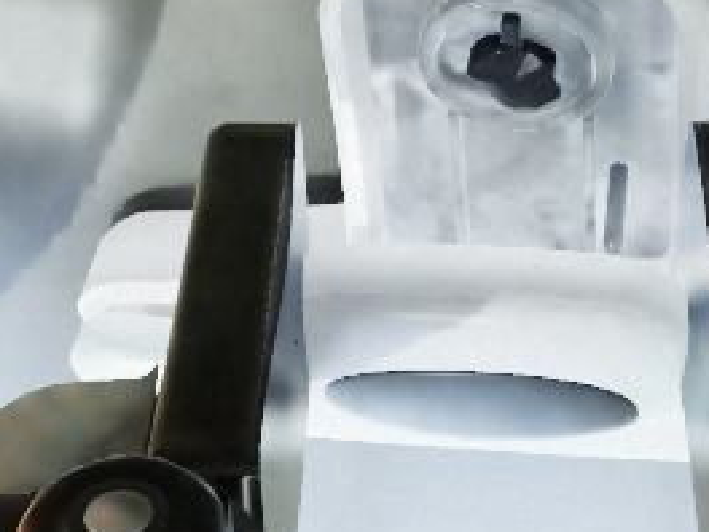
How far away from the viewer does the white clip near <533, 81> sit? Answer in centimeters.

17.0 cm

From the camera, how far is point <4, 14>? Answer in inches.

7.5 in

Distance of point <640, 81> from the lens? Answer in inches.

6.9 in

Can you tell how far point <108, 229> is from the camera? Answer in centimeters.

21.3 cm

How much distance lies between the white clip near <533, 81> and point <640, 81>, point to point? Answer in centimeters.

1.1 cm

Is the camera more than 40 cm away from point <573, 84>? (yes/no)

No

